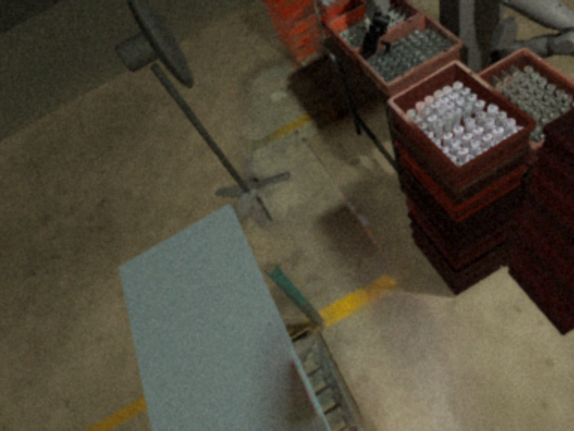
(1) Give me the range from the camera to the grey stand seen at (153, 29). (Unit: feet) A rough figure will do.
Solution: 6 feet
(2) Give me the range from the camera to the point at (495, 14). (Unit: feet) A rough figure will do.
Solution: 7 feet
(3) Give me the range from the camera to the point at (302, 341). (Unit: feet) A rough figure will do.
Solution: 8 feet
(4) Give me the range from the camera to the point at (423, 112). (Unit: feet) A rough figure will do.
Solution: 5 feet
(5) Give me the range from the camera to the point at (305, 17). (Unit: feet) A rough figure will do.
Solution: 11 feet
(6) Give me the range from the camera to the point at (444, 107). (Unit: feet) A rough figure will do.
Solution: 5 feet
